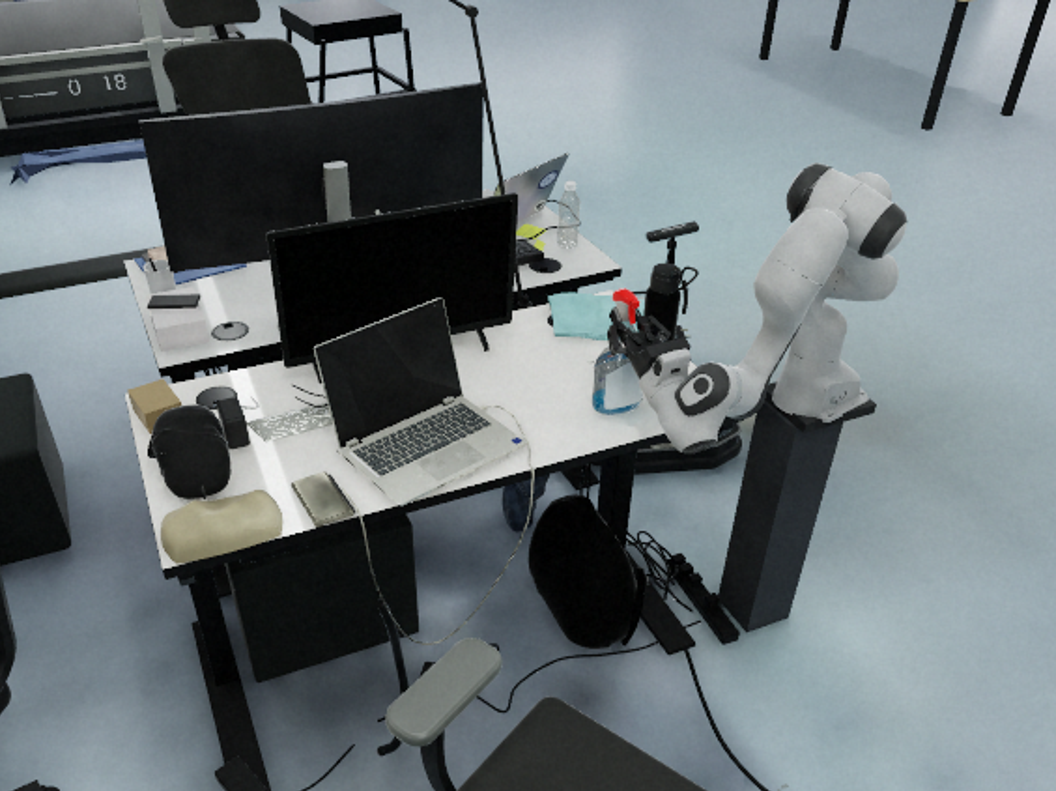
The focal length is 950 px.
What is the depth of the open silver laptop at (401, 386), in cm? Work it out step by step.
True size ≈ 36.5 cm
Edge pixels: (371, 323), (448, 482)
Size in the image = √((448 - 371)² + (482 - 323)²) = 177 px
Distance from the camera = focal length × true size / size in the image = 950 × 36.5 / 177 = 195.9 cm
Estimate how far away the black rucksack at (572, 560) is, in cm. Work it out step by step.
True size ≈ 40.6 cm
Edge pixels: (540, 517), (631, 638)
Size in the image = √((631 - 540)² + (638 - 517)²) = 151 px
Distance from the camera = focal length × true size / size in the image = 950 × 40.6 / 151 = 255.4 cm
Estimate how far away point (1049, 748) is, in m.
2.295
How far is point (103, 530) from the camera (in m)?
2.922
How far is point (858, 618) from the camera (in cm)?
263.1
